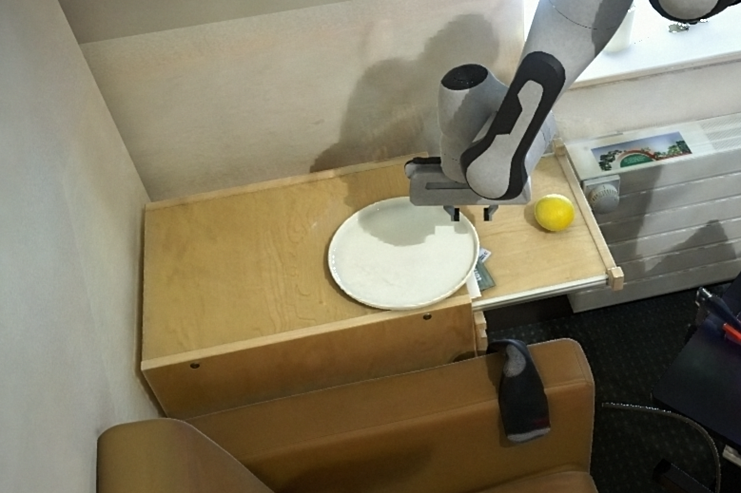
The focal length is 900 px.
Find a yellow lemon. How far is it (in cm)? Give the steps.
Position in the image: (557, 216)
Edge pixels: (534, 212), (574, 212)
Apparent size = 574 − 534 = 40 px
True size ≈ 7.3 cm
Depth = focal length × true size / apparent size = 900 × 7.3 / 40 = 164.2 cm
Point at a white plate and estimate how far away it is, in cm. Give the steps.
Position in the image: (373, 258)
Edge pixels: (333, 236), (470, 273)
Apparent size = √((470 − 333)² + (273 − 236)²) = 142 px
True size ≈ 26.4 cm
Depth = focal length × true size / apparent size = 900 × 26.4 / 142 = 167.3 cm
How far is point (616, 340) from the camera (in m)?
2.38
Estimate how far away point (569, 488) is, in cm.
160.6
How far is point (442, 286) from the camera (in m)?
1.55
